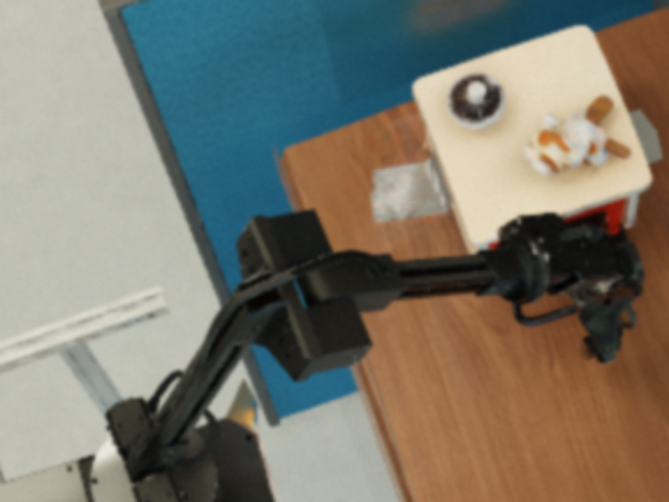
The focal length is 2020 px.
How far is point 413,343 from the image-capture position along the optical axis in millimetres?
1654

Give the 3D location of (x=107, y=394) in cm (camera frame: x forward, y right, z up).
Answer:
(182.8, -20.6, -13.0)

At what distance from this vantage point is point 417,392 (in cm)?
163.9

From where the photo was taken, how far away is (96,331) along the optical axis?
1681mm

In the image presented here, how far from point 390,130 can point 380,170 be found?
0.122ft

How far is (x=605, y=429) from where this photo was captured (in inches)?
63.59

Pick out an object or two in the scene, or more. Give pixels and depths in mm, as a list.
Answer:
- white stuffed toy (568,144): 1557 mm

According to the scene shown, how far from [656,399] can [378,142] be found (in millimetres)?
321

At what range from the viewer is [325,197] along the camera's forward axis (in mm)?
1706

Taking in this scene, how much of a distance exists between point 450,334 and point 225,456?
21.1cm

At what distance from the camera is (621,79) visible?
1720 millimetres

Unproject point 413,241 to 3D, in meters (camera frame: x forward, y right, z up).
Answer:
(1.685, 0.066, 0.008)

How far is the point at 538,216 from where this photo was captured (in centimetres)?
140.9

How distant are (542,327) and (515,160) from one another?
0.484 feet

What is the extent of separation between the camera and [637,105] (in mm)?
1711
